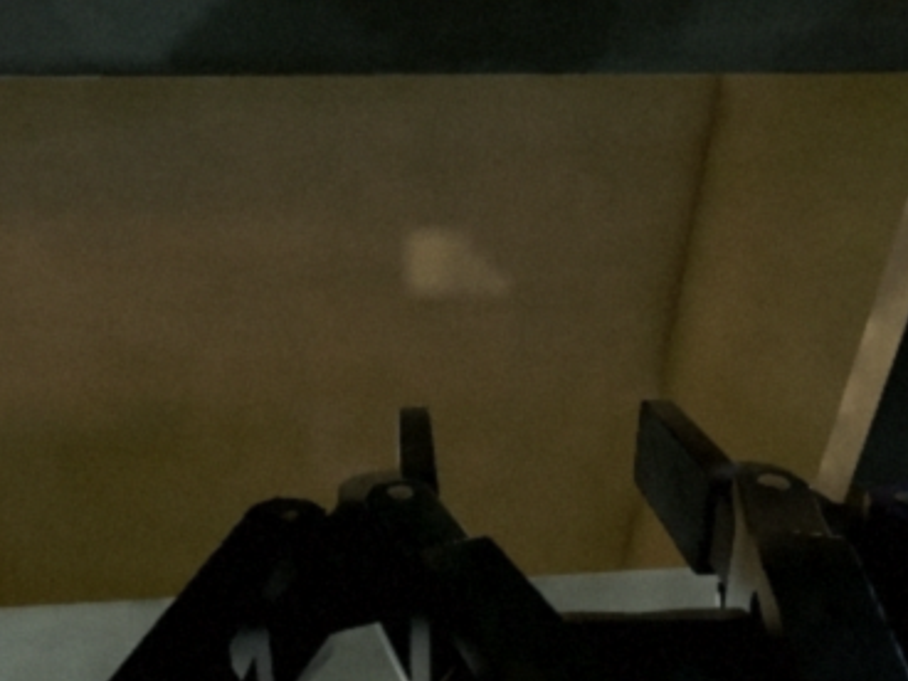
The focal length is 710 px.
- How far must the fingertips go to be at pixel (726, 114)?
- 17.6 centimeters
- To get my fingers lined up with pixel (289, 433), which way and how far do I move sideways?
- Left: 7.6 centimeters
- Work out how far pixel (289, 433) is from the camera's viewpoint.
- 31.6 centimeters
